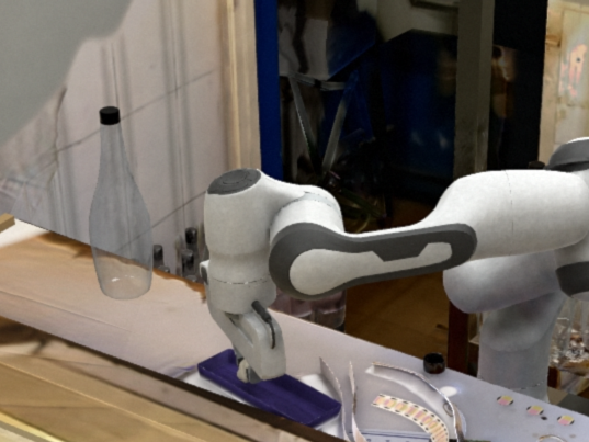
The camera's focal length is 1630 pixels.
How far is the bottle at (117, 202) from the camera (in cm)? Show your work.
Real span ~ 27.2 cm
Endpoints: (111, 125), (126, 299)
Span in the image = sqrt((126 - 111)**2 + (299 - 125)**2) = 175 px
Distance = focal length * real span / span in the image = 1630 * 27.2 / 175 = 253.3 cm
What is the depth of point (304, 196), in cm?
209.2
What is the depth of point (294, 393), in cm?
225.2
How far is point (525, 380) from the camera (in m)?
2.568
